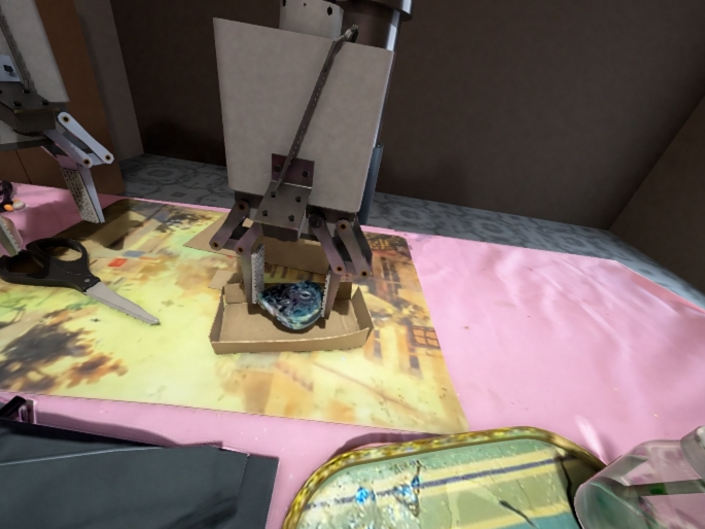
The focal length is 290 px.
1. From this vantage point, how far off is the black handled scissors @ 61,278 in millimeters? Answer in JSON.
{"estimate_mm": 280}
2. delta depth the spot at pixel 539,340 vs the spot at pixel 284,163 in millimeters? Answer in JSON.
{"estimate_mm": 165}
3. Give me the depth of the spot at pixel 271,404. Use millimeters. Answer in JSON.
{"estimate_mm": 226}
4. Does the gap between the lens and the dark blue ornament @ 277,303 exceed 410 millimeters? Answer in JSON.
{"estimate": false}
5. What's the front-to-back distance from the spot at pixel 302,316 to the spot at pixel 184,255, relative to the camera in millimeters? Answer in JSON.
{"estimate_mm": 108}
6. How far does the spot at pixel 11,253 lie from the point of view of this shot in millimeters? Answer in JSON.
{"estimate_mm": 232}
